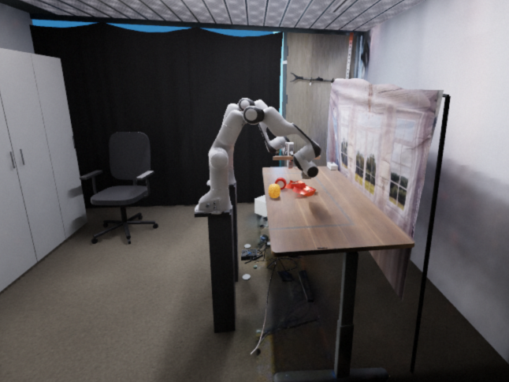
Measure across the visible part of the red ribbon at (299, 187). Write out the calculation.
True span ≈ 31.8 cm
Edge pixels: (275, 181), (315, 191)
Span in pixels = √((315 - 275)² + (191 - 181)²) = 41 px
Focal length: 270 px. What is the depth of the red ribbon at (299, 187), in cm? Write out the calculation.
Depth = focal length · true span / span in pixels = 270 · 31.8 / 41 = 209.4 cm
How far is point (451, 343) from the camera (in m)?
1.812
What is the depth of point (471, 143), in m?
1.943
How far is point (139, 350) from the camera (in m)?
1.724
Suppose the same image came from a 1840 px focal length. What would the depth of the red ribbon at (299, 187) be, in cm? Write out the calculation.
Depth = focal length · true span / span in pixels = 1840 · 31.8 / 41 = 1427.1 cm
